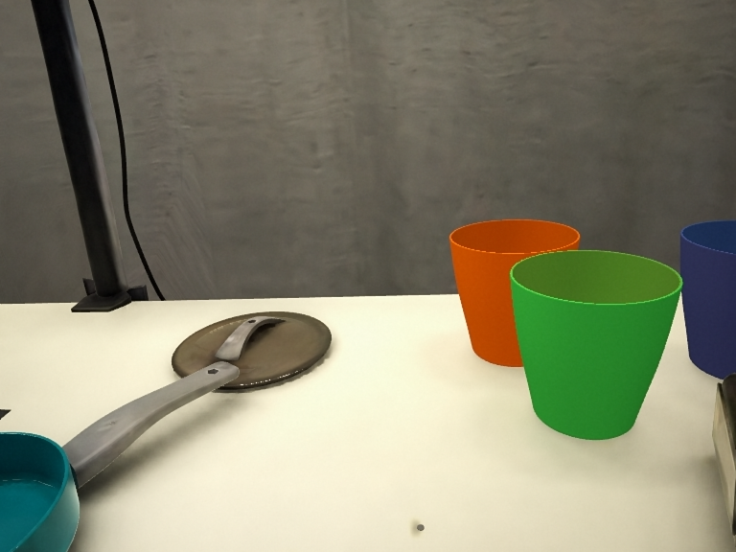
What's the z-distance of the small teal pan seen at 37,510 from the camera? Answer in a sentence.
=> The distance between the camera and the small teal pan seen at 37,510 comes out to 24.6 cm.
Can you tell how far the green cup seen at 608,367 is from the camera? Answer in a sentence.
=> The camera sees the green cup seen at 608,367 at a depth of 24.1 cm.
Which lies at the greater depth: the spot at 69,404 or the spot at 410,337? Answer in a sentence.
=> Seen from the camera, of the spot at 69,404 and the spot at 410,337 the further one is the spot at 410,337.
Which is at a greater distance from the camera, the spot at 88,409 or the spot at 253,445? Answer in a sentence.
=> Between the spot at 253,445 and the spot at 88,409, the one that lies farther from the camera is the spot at 88,409.
